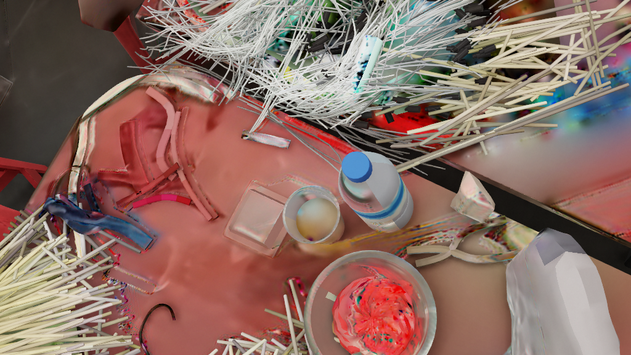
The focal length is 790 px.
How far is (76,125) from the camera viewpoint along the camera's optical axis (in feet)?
3.819

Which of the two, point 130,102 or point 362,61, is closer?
point 362,61

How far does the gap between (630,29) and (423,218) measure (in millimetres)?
355

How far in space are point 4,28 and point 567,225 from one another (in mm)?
1478

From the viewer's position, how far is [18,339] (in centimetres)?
104.5

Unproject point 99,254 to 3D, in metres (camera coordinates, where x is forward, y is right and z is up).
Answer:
(1.104, -0.302, -0.108)

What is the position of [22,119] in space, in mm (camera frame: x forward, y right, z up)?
(1971, -732, 144)

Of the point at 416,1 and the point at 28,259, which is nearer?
the point at 416,1

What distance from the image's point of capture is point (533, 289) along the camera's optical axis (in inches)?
33.85

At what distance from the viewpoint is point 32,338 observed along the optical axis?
102.9 centimetres

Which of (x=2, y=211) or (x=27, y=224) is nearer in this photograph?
(x=27, y=224)

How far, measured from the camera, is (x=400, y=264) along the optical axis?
37.71 inches

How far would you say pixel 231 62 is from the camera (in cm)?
110.1

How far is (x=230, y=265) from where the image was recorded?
3.457ft

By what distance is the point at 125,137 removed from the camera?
1.134 meters

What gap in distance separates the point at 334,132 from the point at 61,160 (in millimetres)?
738

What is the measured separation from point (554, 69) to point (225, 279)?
0.501m
